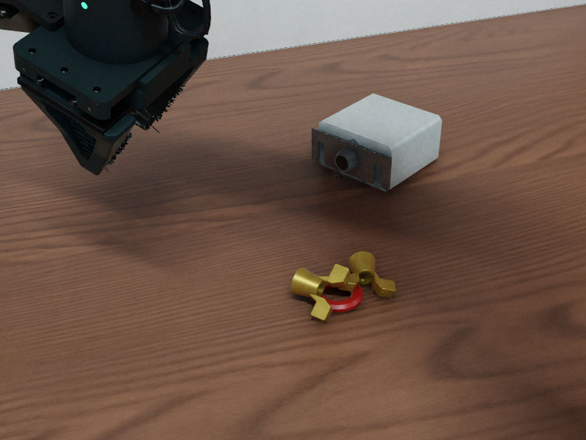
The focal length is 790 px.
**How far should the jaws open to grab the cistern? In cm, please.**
Approx. 11.1 centimetres

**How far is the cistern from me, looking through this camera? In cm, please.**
Approx. 67.0 centimetres

